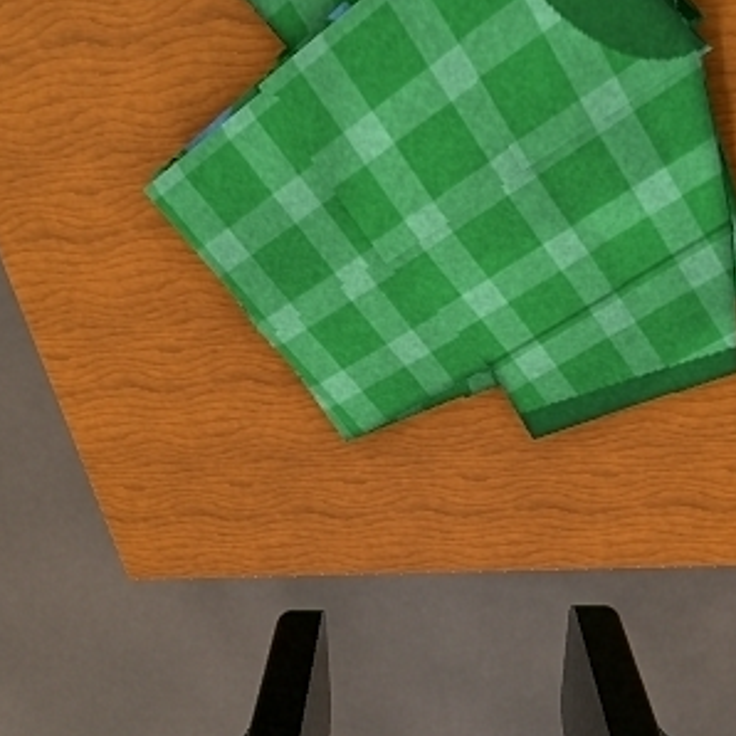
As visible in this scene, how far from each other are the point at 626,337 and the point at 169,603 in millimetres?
435

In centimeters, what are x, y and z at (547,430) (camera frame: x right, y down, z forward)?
(8.6, 3.0, 38.2)

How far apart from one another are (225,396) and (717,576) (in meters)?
0.338

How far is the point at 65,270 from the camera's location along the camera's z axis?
415 mm

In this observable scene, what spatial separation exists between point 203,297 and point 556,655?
0.364 meters

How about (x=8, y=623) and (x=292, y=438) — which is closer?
(x=292, y=438)

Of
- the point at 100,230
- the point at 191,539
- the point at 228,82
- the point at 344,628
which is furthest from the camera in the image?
the point at 344,628

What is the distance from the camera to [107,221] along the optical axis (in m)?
0.398

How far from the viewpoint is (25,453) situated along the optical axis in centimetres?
60.1

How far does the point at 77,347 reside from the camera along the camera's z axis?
431mm

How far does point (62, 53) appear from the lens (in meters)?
0.371

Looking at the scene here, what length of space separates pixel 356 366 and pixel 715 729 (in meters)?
0.415

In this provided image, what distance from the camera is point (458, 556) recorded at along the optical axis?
428 mm

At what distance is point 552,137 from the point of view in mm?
305

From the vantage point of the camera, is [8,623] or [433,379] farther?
[8,623]

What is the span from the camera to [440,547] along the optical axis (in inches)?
16.87

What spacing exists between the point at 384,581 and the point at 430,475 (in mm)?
192

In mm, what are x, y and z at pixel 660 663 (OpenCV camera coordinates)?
(208, 210, 549)

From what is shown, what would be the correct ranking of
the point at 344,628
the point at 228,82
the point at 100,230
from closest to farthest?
the point at 228,82
the point at 100,230
the point at 344,628

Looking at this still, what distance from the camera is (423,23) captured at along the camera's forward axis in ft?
0.985

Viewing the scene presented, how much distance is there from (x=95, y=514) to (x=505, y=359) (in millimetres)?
377

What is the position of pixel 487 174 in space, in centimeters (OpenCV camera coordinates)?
(4.7, -7.4, 31.7)

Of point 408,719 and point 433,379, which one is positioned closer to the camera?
point 433,379
